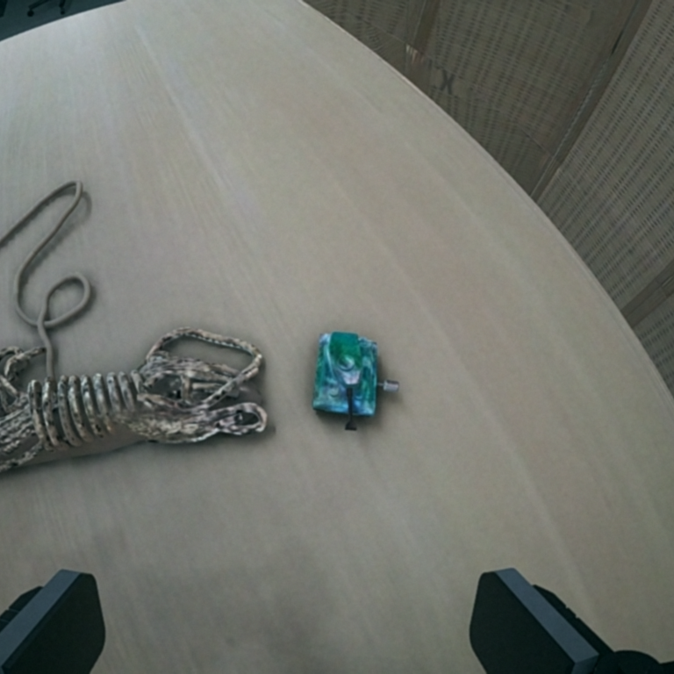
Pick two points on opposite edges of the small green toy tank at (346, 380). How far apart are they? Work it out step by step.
Actual size ≈ 4.8 cm
Opposite edges: (315, 377), (399, 387)
Size in the image = √((399 - 315)² + (387 - 377)²) = 85 px
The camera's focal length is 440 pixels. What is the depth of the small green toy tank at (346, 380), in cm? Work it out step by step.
Distance = focal length × actual size / size in the image = 440 × 4.8 / 85 = 24.8 cm
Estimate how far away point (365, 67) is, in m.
0.46
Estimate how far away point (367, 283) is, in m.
0.30
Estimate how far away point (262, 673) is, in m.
0.18
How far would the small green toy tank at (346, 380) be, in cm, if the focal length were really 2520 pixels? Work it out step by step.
Distance = focal length × actual size / size in the image = 2520 × 4.8 / 85 = 142.3 cm
